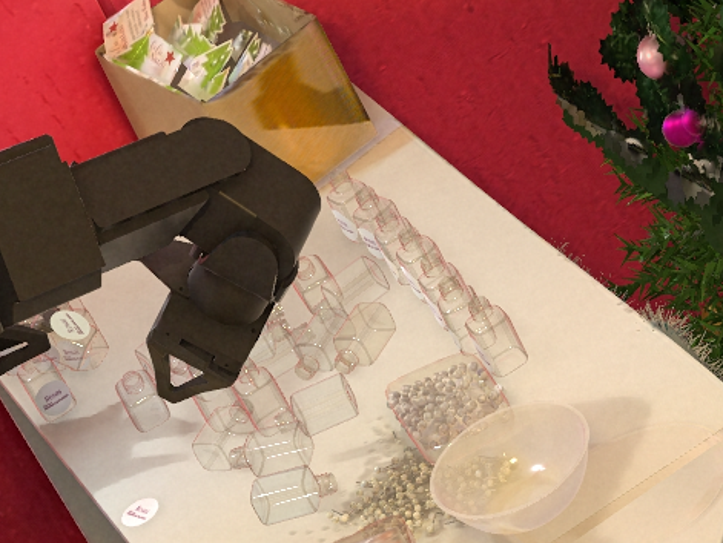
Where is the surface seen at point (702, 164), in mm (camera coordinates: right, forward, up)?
(277, 2987, 87)

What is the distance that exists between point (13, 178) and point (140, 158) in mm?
116

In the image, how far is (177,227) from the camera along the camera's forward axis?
2416 mm

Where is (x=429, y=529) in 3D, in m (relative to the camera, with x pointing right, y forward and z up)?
(0.047, 2.530, -0.178)

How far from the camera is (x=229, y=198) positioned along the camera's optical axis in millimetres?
2414

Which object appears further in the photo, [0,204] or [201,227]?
[201,227]

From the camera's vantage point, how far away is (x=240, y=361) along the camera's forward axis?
97.83 inches

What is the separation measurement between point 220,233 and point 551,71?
74.2 centimetres

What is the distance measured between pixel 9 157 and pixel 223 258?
202 millimetres

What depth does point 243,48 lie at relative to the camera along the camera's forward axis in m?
3.011

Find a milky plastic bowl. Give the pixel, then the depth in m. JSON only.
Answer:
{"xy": [481, 453], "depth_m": 2.541}

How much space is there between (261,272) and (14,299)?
21.7 centimetres

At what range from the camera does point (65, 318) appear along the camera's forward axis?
105.64 inches

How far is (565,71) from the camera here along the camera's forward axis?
10.209ft

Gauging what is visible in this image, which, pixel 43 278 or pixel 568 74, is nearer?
pixel 43 278

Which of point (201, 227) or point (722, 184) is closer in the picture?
point (201, 227)

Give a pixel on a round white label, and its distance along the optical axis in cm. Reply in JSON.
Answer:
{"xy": [65, 325], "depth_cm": 267.7}

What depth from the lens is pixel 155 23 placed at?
3.071 metres

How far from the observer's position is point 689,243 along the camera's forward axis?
3.142 metres
